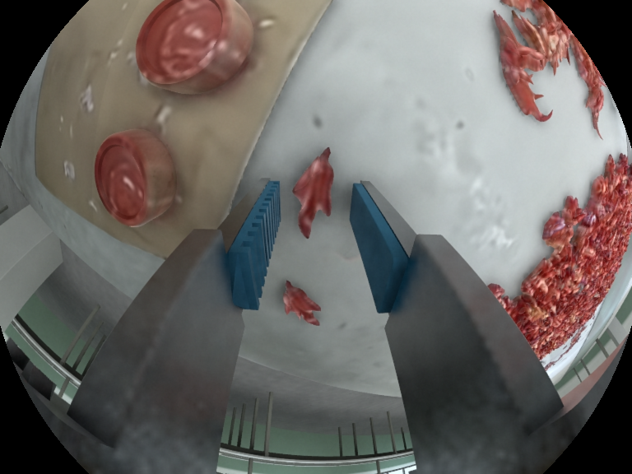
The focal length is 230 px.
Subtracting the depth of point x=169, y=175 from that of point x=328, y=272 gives 4 centimetres.
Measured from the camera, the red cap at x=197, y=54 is 5 centimetres away.
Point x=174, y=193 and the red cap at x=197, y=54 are 6 centimetres apart.
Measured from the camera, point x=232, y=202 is 9 centimetres away.
